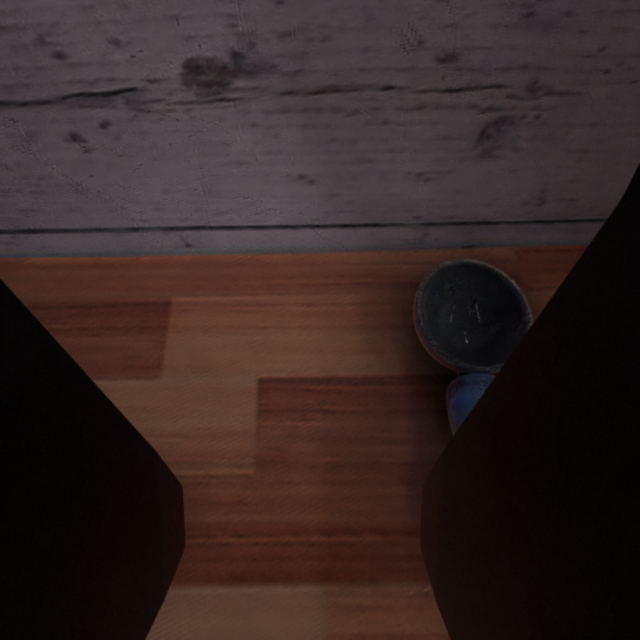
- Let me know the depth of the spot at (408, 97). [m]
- around 0.151 meters
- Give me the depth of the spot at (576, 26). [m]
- around 0.135 meters
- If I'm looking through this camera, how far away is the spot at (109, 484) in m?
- around 0.067 meters
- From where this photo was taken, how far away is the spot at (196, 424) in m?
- around 0.177 meters
